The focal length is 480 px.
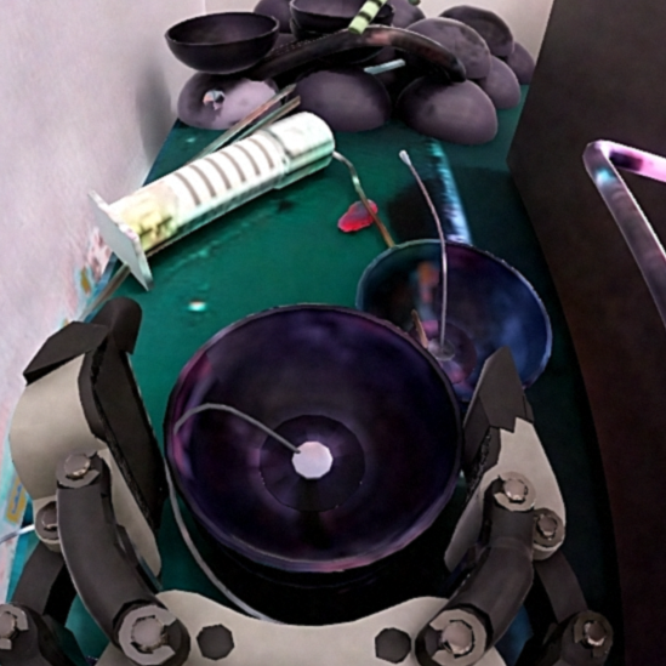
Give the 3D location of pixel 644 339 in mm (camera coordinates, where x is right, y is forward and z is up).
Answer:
(112, 148, 0)

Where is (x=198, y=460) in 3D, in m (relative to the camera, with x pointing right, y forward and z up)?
(-0.037, 0.125, -0.035)

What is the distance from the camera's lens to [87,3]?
200 millimetres

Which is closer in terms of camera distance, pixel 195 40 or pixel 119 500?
pixel 119 500

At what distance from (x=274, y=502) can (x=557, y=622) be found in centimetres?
8.5

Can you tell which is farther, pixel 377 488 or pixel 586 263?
pixel 586 263

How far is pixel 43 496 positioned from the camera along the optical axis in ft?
0.266

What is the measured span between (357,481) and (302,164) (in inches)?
6.98

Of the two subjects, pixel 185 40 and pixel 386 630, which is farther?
pixel 185 40

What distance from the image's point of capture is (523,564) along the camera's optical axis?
63 millimetres

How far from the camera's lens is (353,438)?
147 millimetres

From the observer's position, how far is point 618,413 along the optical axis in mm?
161

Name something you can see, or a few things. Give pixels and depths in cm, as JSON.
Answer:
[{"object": "dark rounded dome", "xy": [444, 115], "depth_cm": 30.1}, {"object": "white striped cylinder", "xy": [238, 166], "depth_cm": 22.8}]

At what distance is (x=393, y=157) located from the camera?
29.4 centimetres

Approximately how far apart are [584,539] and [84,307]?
0.904ft

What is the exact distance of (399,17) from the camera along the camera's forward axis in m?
0.344

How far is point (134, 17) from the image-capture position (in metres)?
0.263

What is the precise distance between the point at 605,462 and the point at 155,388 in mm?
183
